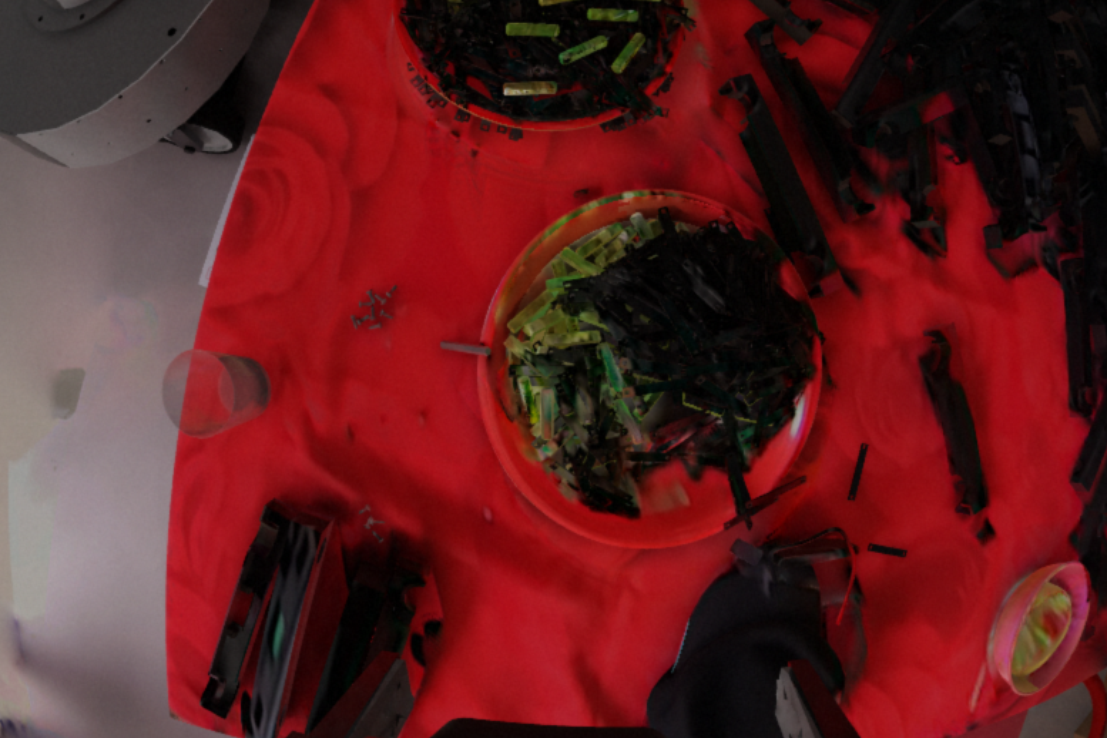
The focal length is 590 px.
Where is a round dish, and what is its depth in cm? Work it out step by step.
Position in the image: (683, 366)
Endpoints: (627, 547), (671, 189)
Apparent span = √((671 - 627)² + (547 - 189)²) = 361 px
Actual span ≈ 26.6 cm
Depth = focal length · actual span / apparent span = 590 · 26.6 / 361 = 43.5 cm
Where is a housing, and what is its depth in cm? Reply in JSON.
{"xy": [265, 543], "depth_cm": 33.9}
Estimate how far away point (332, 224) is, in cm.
39.6
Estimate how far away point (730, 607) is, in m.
0.41
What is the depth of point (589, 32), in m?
0.41
